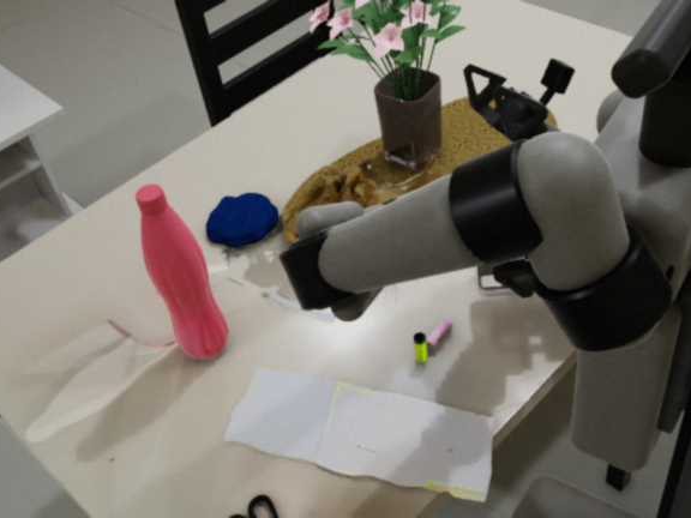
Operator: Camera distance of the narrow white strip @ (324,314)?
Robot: around 1.30 m
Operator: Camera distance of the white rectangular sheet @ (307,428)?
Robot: around 1.16 m
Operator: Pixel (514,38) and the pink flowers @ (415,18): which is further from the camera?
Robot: pixel (514,38)
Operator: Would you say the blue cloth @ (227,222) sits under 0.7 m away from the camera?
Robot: nope
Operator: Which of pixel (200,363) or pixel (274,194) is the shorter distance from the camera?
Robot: pixel (200,363)
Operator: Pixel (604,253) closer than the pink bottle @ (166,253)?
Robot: yep
